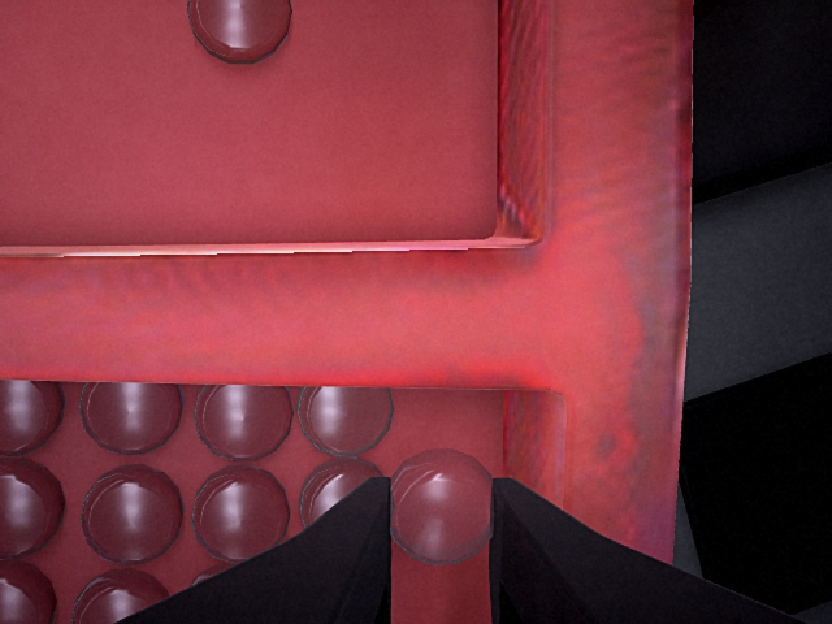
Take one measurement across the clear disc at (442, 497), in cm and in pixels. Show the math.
Actual size ≈ 1.4 cm
Endpoints: (442, 448), (442, 563)
Size in pixels = 563 − 448 = 115 px
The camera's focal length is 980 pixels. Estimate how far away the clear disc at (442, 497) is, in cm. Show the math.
Distance from the camera = focal length × actual size / size in pixels = 980 × 1.4 / 115 = 11.9 cm
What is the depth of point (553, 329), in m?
0.130
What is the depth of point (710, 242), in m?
0.754
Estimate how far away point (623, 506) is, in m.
0.135
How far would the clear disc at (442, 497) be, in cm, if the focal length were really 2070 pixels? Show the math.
Distance from the camera = focal length × actual size / size in pixels = 2070 × 1.4 / 115 = 25.2 cm
